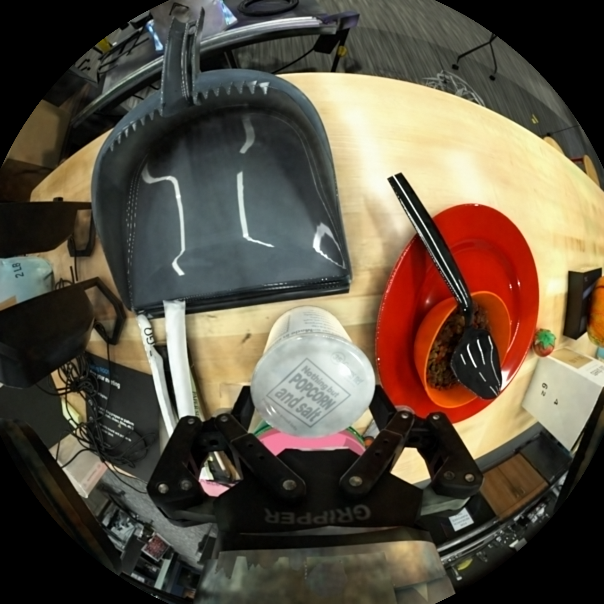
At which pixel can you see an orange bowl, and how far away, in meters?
[426,328], 0.183 meters

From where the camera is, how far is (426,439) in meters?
0.099

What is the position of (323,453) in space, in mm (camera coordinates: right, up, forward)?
(10, -70, 89)

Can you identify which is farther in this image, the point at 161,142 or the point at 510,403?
the point at 510,403

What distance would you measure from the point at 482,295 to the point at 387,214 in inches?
4.74

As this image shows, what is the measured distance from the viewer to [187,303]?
0.202 m

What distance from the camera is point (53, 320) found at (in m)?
0.111

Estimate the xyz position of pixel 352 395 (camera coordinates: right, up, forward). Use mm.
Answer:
(32, -59, 134)

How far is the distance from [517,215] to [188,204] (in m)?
0.398

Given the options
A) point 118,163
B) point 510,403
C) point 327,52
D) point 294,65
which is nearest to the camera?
point 118,163

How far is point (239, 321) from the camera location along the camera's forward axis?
8.33 inches

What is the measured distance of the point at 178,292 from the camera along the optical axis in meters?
0.200

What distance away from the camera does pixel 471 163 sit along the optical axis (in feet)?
0.596

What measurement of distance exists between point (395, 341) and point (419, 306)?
46 mm

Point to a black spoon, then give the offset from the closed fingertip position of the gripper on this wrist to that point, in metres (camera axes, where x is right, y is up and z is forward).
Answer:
[478, 349], offset (0.169, 0.018, 0.010)

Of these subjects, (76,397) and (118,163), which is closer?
(118,163)

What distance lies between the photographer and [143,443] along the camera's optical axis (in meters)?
0.206

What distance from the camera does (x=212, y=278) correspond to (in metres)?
0.196

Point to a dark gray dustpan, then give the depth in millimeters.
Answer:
(172, 222), 185 millimeters

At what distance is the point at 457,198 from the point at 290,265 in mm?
197
